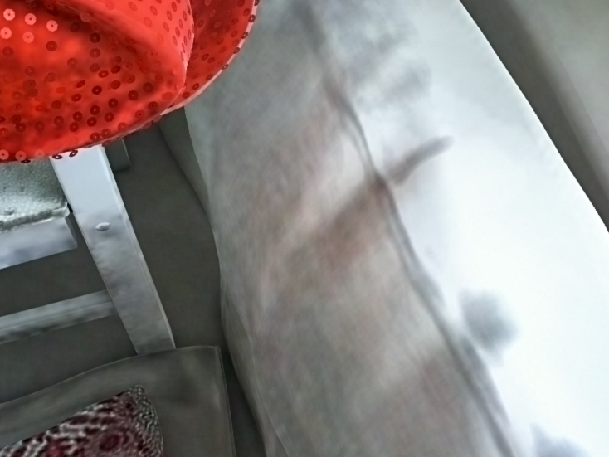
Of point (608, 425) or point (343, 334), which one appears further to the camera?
point (343, 334)

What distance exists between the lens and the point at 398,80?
2.044 ft

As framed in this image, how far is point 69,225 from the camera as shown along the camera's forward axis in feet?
2.337

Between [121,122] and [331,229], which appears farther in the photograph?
[331,229]

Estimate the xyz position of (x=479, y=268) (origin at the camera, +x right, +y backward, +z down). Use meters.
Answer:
(0.085, -0.532, 0.019)

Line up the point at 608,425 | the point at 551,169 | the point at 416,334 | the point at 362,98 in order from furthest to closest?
the point at 362,98, the point at 551,169, the point at 416,334, the point at 608,425

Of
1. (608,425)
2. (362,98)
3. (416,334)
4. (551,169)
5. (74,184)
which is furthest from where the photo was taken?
(74,184)

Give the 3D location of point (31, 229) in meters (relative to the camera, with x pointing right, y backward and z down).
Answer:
(-0.173, -0.695, 0.001)

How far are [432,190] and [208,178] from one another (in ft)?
0.773

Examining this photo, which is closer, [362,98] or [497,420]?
[497,420]

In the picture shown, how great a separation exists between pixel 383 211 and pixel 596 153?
16.7 centimetres

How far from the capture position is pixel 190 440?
795 millimetres

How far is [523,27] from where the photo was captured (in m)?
0.741

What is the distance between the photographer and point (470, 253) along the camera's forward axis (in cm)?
53.8

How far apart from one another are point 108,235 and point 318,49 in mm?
189

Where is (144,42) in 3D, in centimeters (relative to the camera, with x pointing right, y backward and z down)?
(-7.0, -48.0, -8.1)

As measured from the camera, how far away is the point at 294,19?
68.2cm

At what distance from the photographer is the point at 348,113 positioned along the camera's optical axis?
0.624m

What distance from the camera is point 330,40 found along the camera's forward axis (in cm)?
65.3

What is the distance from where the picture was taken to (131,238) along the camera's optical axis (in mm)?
734

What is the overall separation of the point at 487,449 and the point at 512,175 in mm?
159

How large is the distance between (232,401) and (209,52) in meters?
0.378

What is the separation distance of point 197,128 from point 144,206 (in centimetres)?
26.1
